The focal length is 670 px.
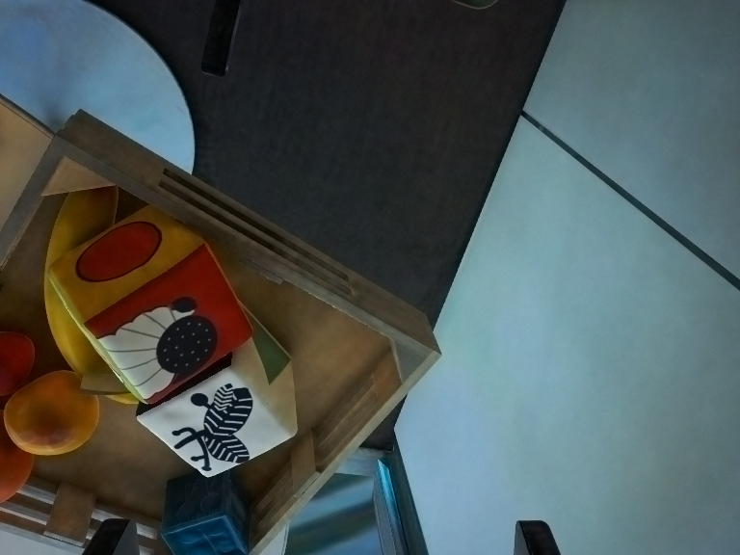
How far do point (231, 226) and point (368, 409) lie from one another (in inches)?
7.25

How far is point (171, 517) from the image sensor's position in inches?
20.77

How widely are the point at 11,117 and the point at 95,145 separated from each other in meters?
0.069

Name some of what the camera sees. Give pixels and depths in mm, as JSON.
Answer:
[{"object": "round fruit", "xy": [66, 426], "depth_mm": 449}]

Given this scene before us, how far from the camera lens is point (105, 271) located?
376mm

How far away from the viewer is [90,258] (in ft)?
1.274

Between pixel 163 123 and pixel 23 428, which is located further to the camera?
pixel 163 123

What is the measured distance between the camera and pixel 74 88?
4.547 ft

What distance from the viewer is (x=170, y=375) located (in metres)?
0.391

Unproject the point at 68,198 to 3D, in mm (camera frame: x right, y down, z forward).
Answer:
(-184, -49, 409)

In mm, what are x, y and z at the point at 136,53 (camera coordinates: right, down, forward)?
(-480, -460, 1371)

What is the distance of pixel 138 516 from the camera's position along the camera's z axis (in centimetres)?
57.0

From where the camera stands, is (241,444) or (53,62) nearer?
(241,444)

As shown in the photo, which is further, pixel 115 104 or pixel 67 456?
pixel 115 104

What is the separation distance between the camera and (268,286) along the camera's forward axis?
48.2cm

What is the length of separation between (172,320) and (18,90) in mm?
1236

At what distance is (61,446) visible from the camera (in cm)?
45.4

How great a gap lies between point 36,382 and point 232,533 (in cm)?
19.1
